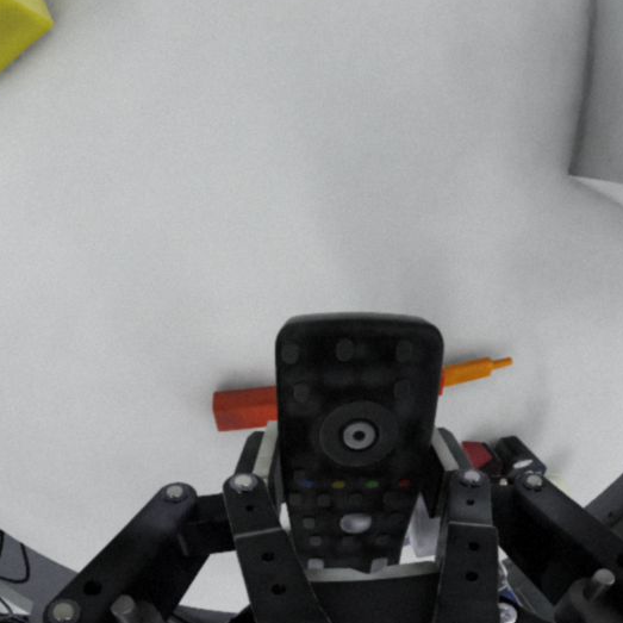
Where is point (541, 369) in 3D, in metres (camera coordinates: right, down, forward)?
(0.179, 0.048, 0.251)

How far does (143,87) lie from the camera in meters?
0.14

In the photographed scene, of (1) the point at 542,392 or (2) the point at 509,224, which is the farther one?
(1) the point at 542,392

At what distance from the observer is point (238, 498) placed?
89mm

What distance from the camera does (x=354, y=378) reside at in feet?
0.35

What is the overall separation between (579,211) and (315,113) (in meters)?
0.19

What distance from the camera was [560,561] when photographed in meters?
0.07

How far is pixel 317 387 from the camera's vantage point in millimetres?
109

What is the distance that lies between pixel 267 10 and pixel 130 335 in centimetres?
17.6

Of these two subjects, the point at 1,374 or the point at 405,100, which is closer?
the point at 405,100

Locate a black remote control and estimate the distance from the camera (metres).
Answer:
(344, 381), 0.109 metres

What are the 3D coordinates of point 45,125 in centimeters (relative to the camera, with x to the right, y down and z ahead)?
(-13.0, -8.7, 13.2)

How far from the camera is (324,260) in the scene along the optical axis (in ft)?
0.61

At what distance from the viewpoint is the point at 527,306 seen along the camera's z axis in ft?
0.73

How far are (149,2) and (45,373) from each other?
0.21m

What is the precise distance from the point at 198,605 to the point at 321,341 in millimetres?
420

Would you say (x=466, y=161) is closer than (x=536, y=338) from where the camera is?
Yes

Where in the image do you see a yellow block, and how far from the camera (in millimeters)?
(12, 8), 78 millimeters

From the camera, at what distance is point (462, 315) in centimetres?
21.4
